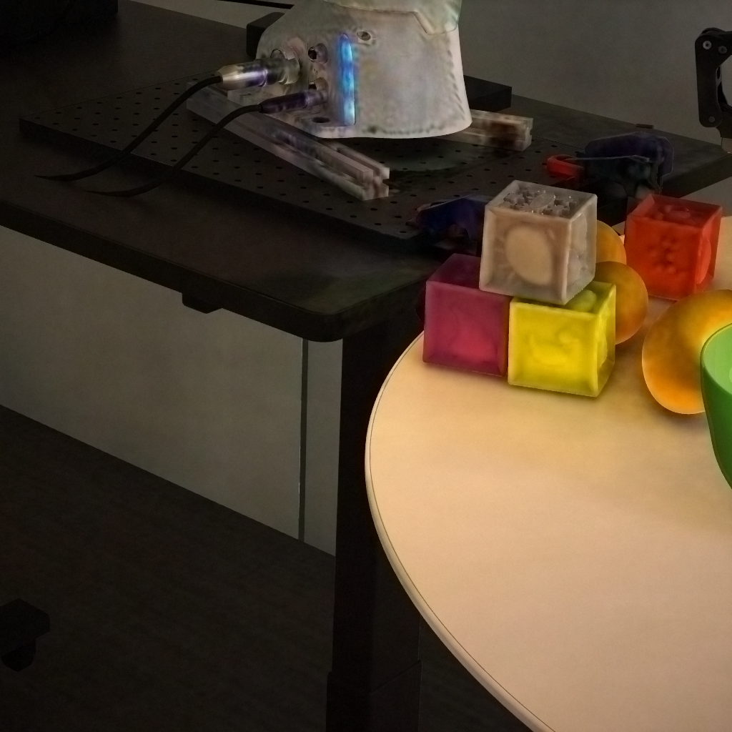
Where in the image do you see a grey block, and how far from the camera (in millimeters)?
(529, 236), 1083 millimeters

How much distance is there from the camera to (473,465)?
102.0 centimetres

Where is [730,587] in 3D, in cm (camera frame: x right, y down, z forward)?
(18.2, 11.0, 90.8)

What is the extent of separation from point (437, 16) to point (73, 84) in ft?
1.539

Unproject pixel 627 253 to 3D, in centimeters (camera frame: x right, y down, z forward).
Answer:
(18.0, -7.7, 125.3)

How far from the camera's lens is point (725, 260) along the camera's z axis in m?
1.325

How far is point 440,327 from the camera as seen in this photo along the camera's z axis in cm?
113.4

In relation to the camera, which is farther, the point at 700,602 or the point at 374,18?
the point at 374,18

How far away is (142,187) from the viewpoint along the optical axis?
1508 mm

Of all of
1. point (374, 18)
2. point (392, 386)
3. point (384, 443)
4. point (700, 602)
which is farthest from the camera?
point (374, 18)

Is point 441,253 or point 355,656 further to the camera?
point 355,656

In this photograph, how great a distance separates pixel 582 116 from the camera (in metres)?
1.786

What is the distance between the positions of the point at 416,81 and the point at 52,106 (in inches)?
16.10

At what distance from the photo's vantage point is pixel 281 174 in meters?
1.543

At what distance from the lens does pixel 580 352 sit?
1.099m

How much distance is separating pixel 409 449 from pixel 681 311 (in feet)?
0.702

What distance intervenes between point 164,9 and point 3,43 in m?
0.280

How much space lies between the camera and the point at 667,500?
0.989 metres
